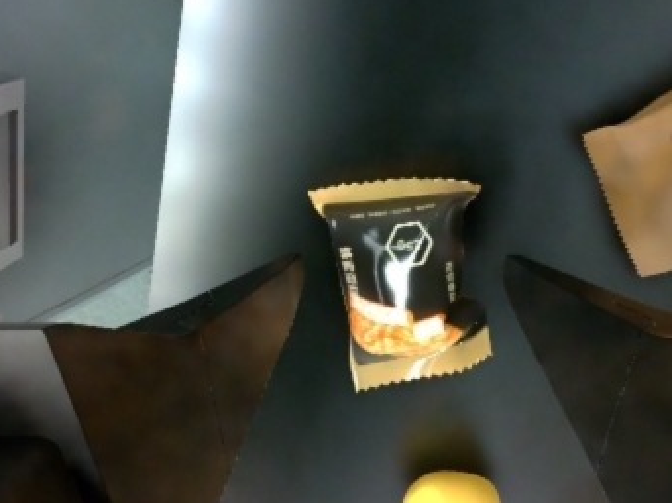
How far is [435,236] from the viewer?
8.9 cm

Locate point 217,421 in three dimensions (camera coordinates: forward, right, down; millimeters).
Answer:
(72, -21, 32)

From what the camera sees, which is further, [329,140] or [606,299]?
[329,140]

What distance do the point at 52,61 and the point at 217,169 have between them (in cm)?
26.2

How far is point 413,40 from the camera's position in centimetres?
8.5

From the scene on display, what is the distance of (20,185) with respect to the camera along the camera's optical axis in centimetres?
29.3

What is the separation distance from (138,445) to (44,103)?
1.090 feet

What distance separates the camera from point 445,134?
96mm

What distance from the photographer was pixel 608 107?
0.08m

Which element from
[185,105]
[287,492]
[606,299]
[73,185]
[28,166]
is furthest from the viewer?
[73,185]

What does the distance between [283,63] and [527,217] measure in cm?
9.9

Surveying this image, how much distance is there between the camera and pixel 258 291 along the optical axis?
8.1 cm

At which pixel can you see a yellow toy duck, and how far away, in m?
[441,498], 0.154 m

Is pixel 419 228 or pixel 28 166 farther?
pixel 28 166

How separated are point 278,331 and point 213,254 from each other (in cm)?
5.1

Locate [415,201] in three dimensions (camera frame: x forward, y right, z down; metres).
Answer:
(0.095, 0.026, -0.017)

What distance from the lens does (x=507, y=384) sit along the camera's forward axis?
139 mm

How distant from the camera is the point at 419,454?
0.541 feet
